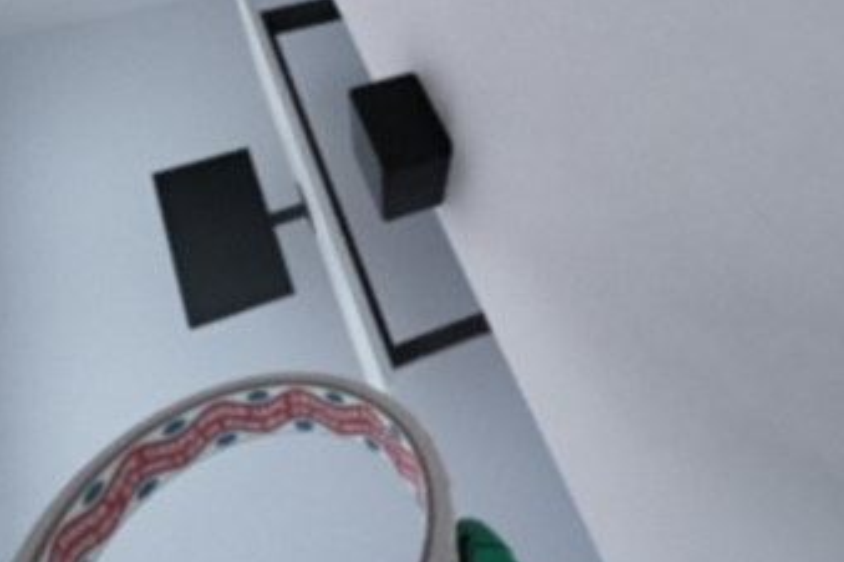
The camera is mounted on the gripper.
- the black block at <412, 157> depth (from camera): 0.19 m
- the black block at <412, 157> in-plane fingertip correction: 0.00 m to the right and 0.08 m up
